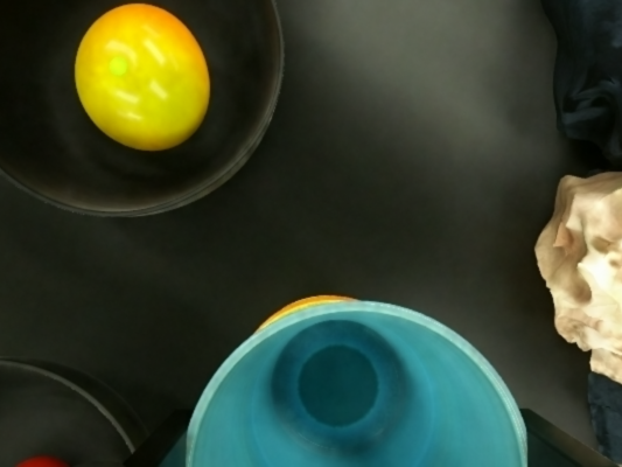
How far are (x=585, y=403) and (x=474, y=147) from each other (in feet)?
0.58

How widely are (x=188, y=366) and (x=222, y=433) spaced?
6.90 inches

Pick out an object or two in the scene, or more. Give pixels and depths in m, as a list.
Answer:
- yellow ball [153, 64]: 0.234 m

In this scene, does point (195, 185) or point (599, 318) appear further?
point (195, 185)

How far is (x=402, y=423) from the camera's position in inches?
6.88

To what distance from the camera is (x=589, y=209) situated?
23.5cm

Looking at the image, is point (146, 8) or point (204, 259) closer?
point (146, 8)

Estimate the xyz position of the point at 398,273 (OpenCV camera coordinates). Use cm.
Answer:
(5.5, 2.6, 29.4)

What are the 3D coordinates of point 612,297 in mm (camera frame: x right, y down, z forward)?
(145, 31, 223)

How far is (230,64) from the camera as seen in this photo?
29.6 centimetres

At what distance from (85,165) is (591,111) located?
11.57 inches

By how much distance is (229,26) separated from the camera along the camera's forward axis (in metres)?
0.29

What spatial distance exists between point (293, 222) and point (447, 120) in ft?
0.39

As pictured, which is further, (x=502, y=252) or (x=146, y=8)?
(x=502, y=252)

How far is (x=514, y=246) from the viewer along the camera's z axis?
29.6 cm

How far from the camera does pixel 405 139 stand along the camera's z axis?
30.0cm

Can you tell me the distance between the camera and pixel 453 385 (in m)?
0.13

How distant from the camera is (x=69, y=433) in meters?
0.28
